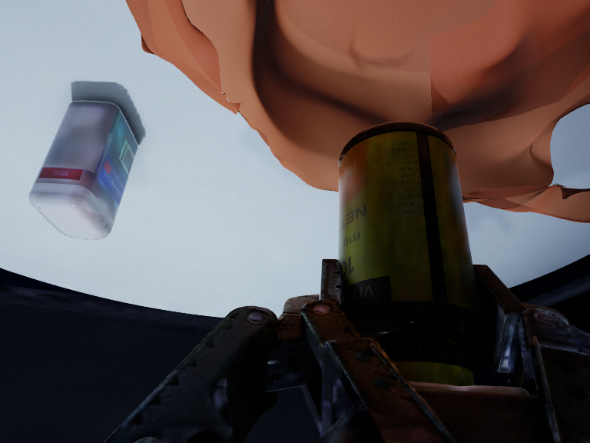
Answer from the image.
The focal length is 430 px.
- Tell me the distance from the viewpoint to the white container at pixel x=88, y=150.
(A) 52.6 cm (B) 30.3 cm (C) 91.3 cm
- B
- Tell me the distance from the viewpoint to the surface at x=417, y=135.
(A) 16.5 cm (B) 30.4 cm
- A
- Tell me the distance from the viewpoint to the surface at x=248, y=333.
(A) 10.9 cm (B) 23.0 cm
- A
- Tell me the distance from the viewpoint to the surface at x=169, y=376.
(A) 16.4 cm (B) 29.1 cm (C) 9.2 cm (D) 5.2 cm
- C
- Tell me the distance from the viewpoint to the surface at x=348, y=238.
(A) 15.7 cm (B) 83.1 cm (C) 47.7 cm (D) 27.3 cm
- A
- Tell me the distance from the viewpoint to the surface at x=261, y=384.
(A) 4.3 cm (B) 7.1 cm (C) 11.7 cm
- C
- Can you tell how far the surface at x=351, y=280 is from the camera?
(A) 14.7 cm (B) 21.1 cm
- A
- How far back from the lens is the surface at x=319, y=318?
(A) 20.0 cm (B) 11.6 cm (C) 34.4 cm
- B
